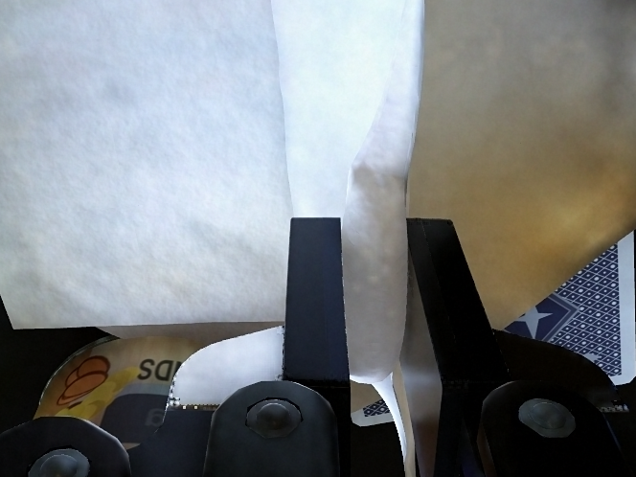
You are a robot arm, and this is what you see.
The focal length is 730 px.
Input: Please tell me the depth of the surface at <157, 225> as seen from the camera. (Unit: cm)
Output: Roughly 19.3 centimetres from the viewpoint.
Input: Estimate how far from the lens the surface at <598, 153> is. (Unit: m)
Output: Estimated at 0.187 metres.
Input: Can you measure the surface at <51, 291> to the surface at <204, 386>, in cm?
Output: ~13.7 centimetres
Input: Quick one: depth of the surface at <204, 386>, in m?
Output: About 0.079 metres from the camera.
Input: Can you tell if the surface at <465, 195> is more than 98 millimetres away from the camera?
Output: yes
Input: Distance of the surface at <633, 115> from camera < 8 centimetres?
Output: no
